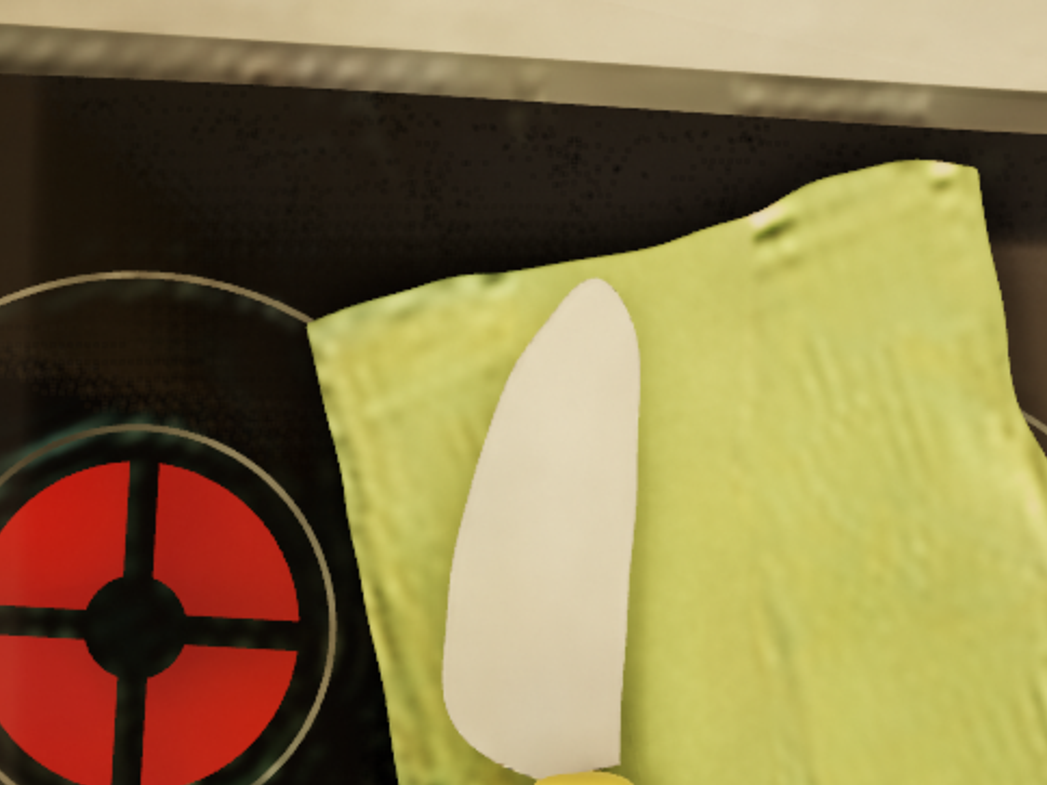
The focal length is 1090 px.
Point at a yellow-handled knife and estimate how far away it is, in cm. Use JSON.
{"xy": [544, 517], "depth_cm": 15.6}
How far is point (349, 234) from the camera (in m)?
0.168
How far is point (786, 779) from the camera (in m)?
0.160
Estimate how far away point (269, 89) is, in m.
0.167
